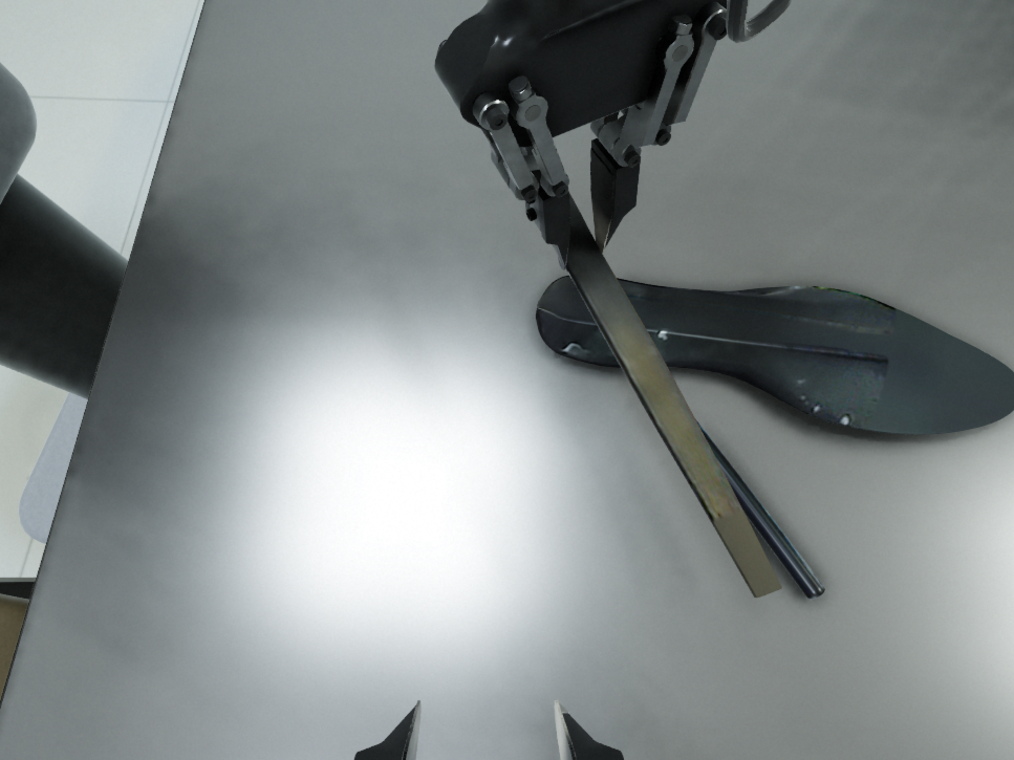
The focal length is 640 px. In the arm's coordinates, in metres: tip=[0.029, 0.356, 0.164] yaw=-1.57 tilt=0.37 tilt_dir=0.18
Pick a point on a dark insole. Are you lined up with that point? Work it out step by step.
Dark insole: at (940, 373)
Going straight down, the gripper lands at: (506, 647)
Gap right in the image ≈ 0.246 m
Gap up in the image ≈ 0.143 m
Image right, in the arm's axes = (cos(yaw), sin(yaw)) = (cos(-1.57), sin(-1.57)) = (0.001, -1.000)
Image up, in the arm's axes = (-sin(yaw), cos(yaw)) = (1.000, 0.001)
Move = gap right * image right + gap up * image up = 0.246 * (0.001, -1.000) + 0.143 * (1.000, 0.001) = (0.143, -0.246) m
New position = tip + move = (0.029, 0.356) + (0.143, -0.246) = (0.172, 0.110) m
Distance to move = sqrt(0.143^2 + (-0.246)^2) = 0.285 m
Lined up (within 0.02 m)? 0.285 >= 0.02, so no
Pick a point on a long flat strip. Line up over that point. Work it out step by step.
Long flat strip: at (602, 292)
Going straight down, the gripper lands at: (506, 647)
Gap right in the image ≈ 0.049 m
Gap up in the image ≈ 0.158 m
Image right, in the arm's axes = (cos(yaw), sin(yaw)) = (cos(-1.57), sin(-1.57)) = (0.001, -1.000)
Image up, in the arm's axes = (-sin(yaw), cos(yaw)) = (1.000, 0.001)
Move = gap right * image right + gap up * image up = 0.049 * (0.001, -1.000) + 0.158 * (1.000, 0.001) = (0.158, -0.049) m
New position = tip + move = (0.029, 0.356) + (0.158, -0.049) = (0.187, 0.307) m
Distance to move = sqrt(0.158^2 + (-0.049)^2) = 0.165 m
Lined up before the move (within 0.02 m)? 0.165 >= 0.02, so no
